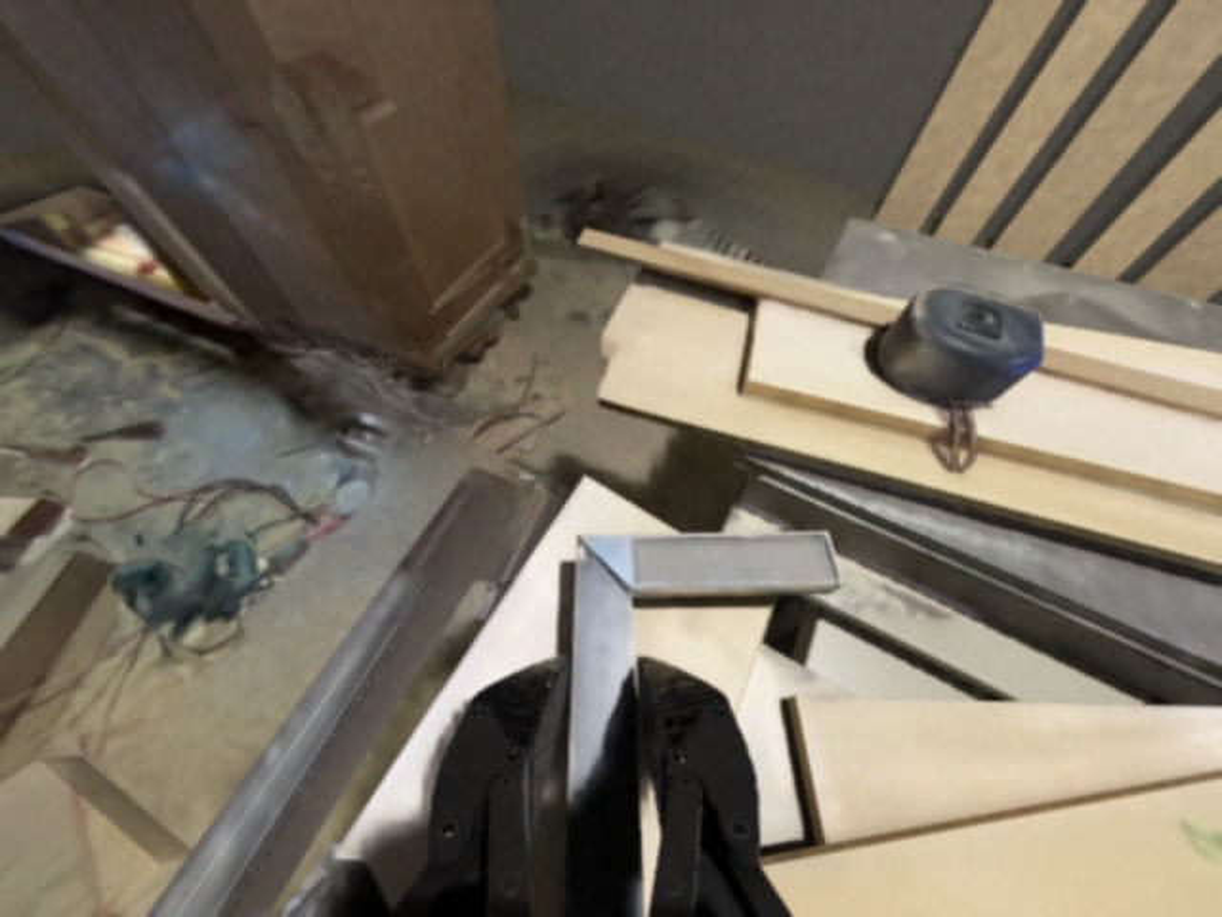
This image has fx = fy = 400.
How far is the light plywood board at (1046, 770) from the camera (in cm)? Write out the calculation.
Actual size ≈ 19.2 cm
Edge pixels: (801, 770), (1216, 770)
Apparent size = 1216 - 801 = 415 px
Distance from the camera = focal length * actual size / apparent size = 400 * 19.2 / 415 = 18.5 cm
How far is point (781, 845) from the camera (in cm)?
18.2
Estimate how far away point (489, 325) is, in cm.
173.1
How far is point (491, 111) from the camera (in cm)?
116.4
